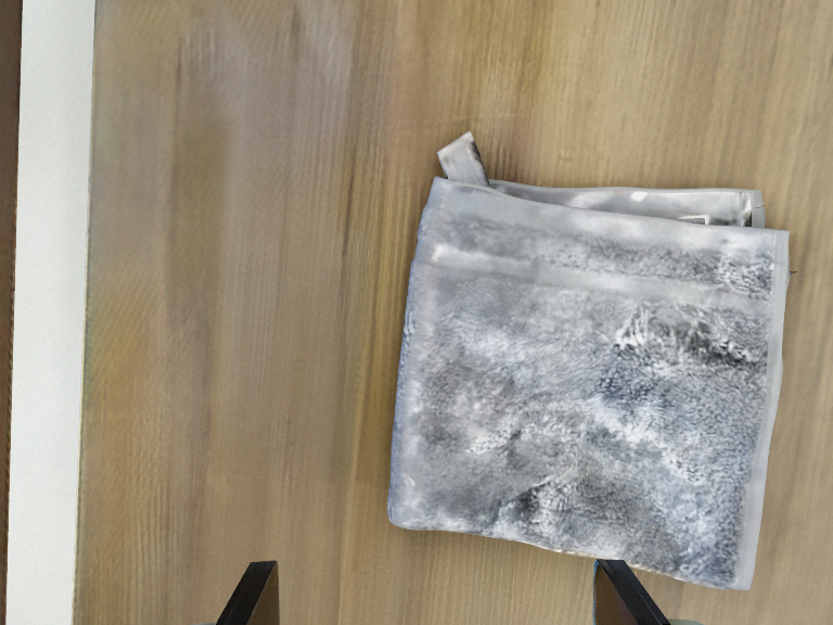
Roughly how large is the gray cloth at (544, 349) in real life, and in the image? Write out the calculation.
Real span: about 17.2 cm
Endpoints: (404, 323), (779, 395)
Apparent span = sqrt((779 - 404)^2 + (395 - 323)^2) = 382 px
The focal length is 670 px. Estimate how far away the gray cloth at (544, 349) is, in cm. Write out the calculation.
Depth = focal length * real span / apparent span = 670 * 17.2 / 382 = 30.2 cm
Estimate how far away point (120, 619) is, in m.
0.398
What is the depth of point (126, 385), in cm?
38.0
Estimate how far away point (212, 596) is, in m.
0.386
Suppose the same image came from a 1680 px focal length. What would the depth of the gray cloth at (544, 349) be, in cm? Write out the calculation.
Depth = focal length * real span / apparent span = 1680 * 17.2 / 382 = 75.6 cm
